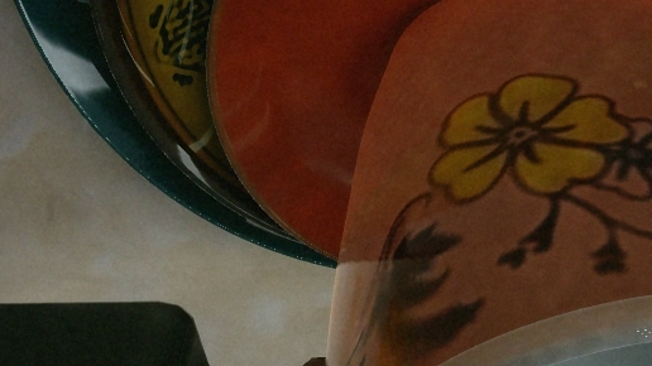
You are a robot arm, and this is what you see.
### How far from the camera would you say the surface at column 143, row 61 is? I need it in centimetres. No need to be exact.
19 cm

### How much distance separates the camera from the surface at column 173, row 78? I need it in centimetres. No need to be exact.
20 cm

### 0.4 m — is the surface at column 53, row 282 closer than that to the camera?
Yes

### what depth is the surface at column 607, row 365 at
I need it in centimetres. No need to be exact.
17 cm

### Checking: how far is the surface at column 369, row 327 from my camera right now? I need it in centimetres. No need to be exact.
11 cm

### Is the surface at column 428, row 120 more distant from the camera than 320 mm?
No

